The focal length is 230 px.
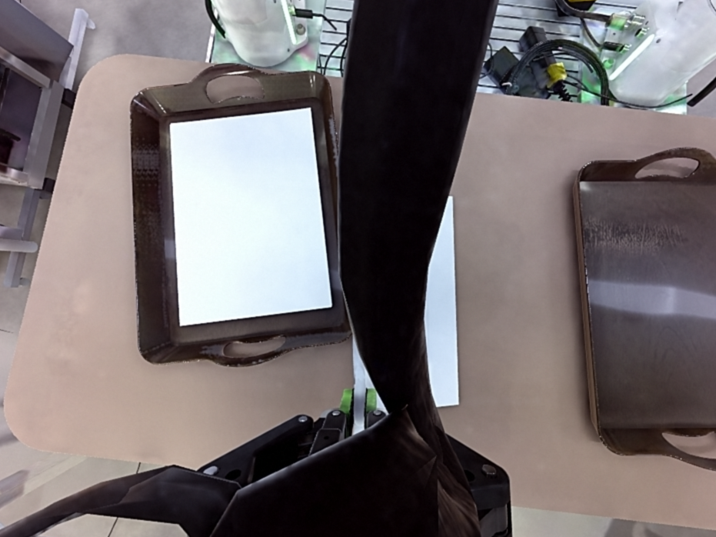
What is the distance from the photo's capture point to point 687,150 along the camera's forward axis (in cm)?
29.2

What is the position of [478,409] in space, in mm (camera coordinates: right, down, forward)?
(171, 197, 313)

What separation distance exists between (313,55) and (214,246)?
19.29 inches

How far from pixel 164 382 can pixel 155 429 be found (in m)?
0.063

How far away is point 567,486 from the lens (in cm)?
29.6

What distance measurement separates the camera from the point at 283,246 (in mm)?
340

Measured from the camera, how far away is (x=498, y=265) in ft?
1.086

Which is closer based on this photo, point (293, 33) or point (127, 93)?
point (127, 93)

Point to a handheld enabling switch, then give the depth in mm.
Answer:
(546,84), 466 mm

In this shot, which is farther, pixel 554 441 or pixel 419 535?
pixel 554 441

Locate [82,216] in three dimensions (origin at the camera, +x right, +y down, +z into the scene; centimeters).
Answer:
(-40.5, -7.7, 37.6)

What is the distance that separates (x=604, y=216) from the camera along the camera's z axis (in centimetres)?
32.5

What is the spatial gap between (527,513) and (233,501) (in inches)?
71.55

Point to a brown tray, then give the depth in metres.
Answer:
(151, 276), 0.342 metres

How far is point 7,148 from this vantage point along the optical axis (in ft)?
3.886

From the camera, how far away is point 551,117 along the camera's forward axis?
349mm

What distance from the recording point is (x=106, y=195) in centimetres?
37.7

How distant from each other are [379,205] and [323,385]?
341mm

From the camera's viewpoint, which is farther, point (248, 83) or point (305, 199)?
point (248, 83)
